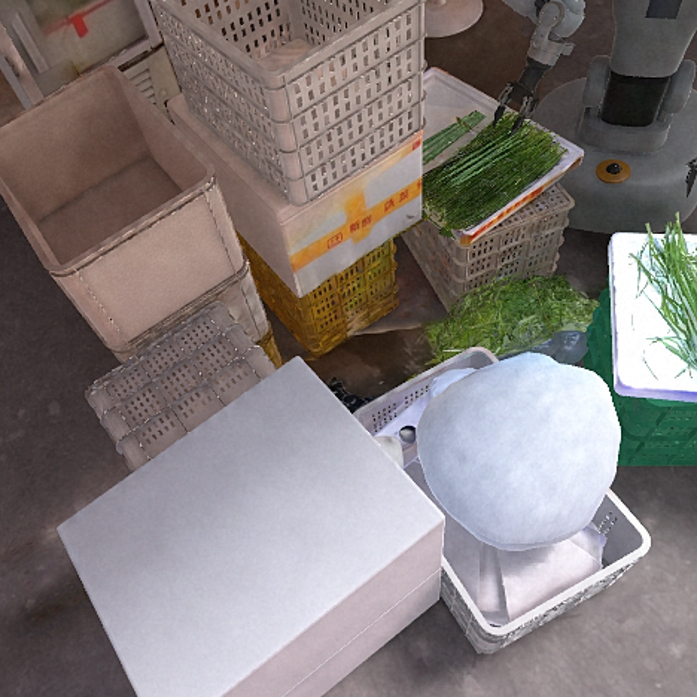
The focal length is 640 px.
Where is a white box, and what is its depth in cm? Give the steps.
Pixel: (222, 581)
Edges: (120, 661), (397, 463)
Size in pixels = √((397 − 120)² + (661 − 463)²) = 340 px
Actual size ≈ 58.5 cm
Distance = focal length × actual size / size in pixels = 640 × 58.5 / 340 = 110.1 cm
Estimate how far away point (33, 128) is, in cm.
164.5
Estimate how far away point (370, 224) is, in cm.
172.4
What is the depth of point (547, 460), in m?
1.31
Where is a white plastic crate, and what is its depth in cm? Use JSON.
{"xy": [630, 548], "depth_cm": 144.3}
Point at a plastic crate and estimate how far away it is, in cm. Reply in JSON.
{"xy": [303, 97], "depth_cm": 127.9}
